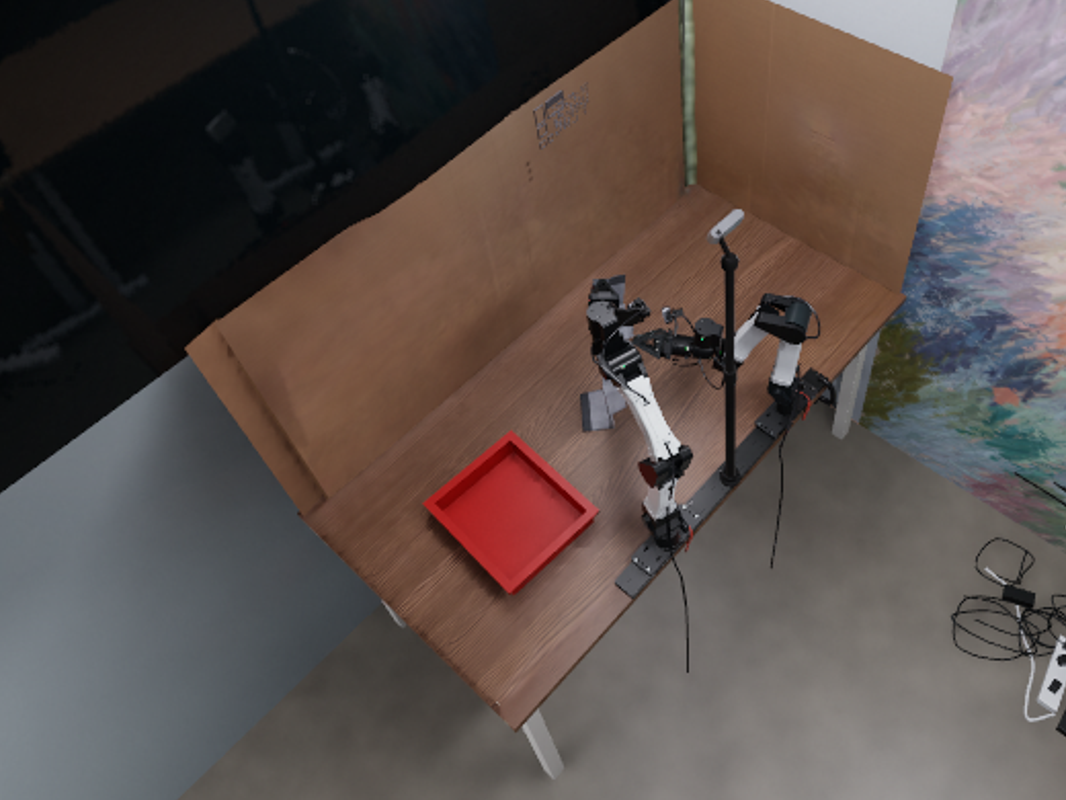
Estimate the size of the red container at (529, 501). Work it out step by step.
Actual span ≈ 29.6 cm
Edges: (468, 551), (553, 469)
Span in pixels = √((553 − 468)² + (551 − 469)²) = 118 px
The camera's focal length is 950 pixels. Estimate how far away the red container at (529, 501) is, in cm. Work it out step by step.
Distance from the camera = focal length × actual span ÷ span in pixels = 950 × 29.6 ÷ 118 = 238.3 cm
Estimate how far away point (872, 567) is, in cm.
310.1
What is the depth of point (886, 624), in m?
2.98
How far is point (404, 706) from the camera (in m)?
2.93
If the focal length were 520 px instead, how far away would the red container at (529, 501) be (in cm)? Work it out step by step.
Distance from the camera = focal length × actual span ÷ span in pixels = 520 × 29.6 ÷ 118 = 130.4 cm
